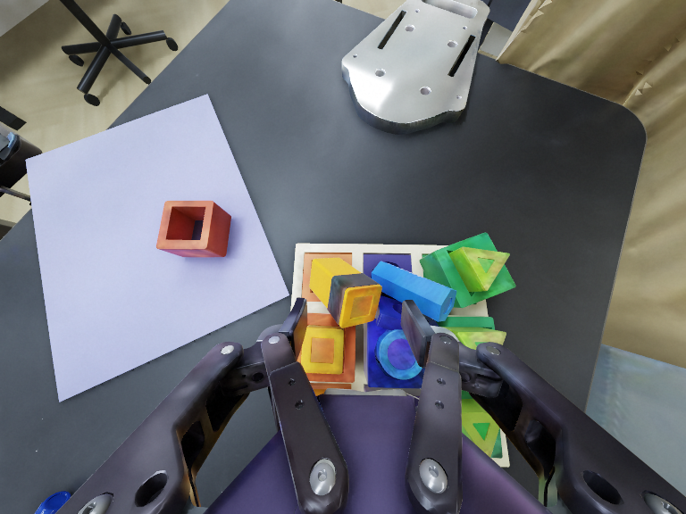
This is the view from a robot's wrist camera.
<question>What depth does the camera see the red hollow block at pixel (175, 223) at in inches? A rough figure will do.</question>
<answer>9</answer>
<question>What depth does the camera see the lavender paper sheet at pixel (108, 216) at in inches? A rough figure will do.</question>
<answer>10</answer>
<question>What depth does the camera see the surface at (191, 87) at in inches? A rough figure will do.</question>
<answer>12</answer>
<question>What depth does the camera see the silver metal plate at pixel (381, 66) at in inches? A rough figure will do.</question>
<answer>11</answer>
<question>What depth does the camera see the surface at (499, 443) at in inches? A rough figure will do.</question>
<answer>7</answer>
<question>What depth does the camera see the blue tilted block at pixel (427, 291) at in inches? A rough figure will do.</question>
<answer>7</answer>
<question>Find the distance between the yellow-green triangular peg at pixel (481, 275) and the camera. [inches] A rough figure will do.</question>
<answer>6</answer>
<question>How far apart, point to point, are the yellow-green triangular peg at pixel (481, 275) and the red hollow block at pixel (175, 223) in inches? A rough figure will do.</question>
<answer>12</answer>
